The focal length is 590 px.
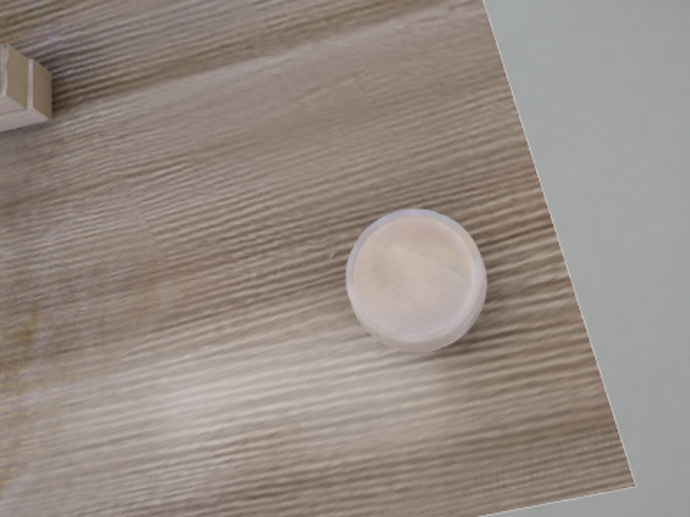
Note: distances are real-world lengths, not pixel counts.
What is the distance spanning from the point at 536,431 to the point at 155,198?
20.7cm

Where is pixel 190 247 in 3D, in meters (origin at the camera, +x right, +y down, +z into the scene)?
(-0.074, -0.005, 0.287)

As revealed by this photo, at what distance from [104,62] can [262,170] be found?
11.4cm

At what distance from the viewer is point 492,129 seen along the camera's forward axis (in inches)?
10.73

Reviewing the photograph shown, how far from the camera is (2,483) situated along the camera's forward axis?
0.910 feet

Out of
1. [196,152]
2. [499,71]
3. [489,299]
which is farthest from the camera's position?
[196,152]

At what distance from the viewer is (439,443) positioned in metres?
0.25

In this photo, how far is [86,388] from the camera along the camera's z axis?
0.920 feet

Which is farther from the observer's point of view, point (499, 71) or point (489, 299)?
point (499, 71)

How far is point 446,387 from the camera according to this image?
25.0 centimetres

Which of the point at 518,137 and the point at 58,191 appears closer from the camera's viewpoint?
the point at 518,137

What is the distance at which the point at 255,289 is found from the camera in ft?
0.91

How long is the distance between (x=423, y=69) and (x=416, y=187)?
60mm

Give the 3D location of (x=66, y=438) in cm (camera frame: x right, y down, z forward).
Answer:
(-12.9, 8.3, 27.6)

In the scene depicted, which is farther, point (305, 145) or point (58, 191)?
point (58, 191)

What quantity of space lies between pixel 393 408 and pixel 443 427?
0.073ft

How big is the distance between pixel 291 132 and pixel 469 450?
6.59 inches

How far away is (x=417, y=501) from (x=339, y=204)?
5.26 inches

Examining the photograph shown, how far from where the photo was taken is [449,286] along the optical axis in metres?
0.22

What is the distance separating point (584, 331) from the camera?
0.805 ft

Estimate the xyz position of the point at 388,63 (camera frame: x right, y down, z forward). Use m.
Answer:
(0.022, -0.095, 0.290)

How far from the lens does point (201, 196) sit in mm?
292

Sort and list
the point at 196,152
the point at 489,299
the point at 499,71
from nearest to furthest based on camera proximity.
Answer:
the point at 489,299 → the point at 499,71 → the point at 196,152
